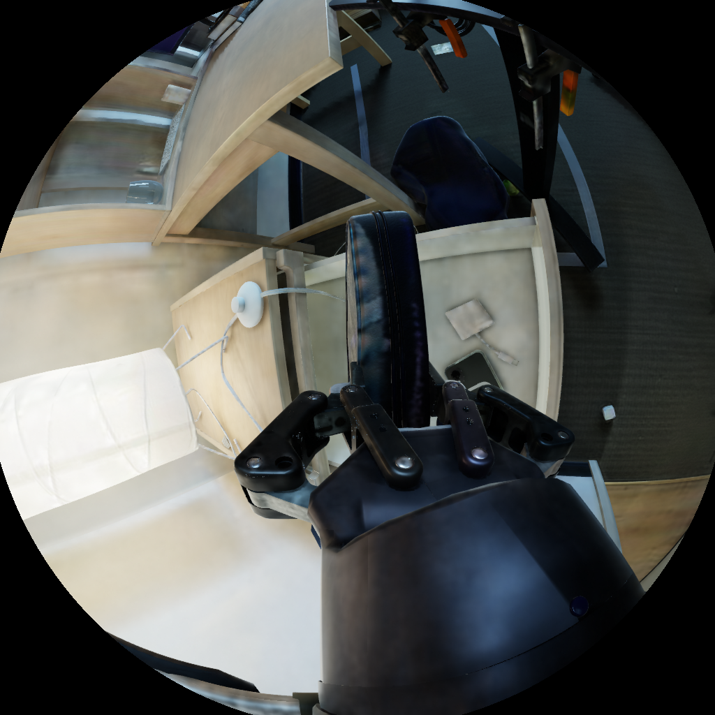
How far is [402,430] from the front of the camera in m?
0.10

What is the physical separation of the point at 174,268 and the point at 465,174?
1.00m

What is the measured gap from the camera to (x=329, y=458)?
44.9cm

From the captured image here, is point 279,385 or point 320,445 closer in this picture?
point 320,445

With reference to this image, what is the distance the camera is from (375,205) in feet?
2.34

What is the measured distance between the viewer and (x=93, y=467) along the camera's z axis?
0.20 meters

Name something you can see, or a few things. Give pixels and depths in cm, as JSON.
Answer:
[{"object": "white adapter", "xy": [473, 319], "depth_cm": 35.5}, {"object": "white lamp foot switch", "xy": [250, 298], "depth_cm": 33.5}]

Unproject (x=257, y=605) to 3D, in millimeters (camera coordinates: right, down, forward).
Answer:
(-220, 545, 345)

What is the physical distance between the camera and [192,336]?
0.54m

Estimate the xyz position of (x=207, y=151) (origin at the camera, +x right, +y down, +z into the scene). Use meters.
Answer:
(-0.300, -0.412, 0.331)

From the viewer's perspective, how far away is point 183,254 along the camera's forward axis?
73.5 cm

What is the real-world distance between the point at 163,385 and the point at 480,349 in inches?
19.42

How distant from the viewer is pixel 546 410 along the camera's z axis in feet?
0.71

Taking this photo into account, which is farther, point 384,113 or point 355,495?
point 384,113

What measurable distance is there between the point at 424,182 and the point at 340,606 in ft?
2.88

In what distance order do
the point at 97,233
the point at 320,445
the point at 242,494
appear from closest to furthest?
the point at 320,445, the point at 97,233, the point at 242,494

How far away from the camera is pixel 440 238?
0.888 feet

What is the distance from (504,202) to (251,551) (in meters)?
1.26
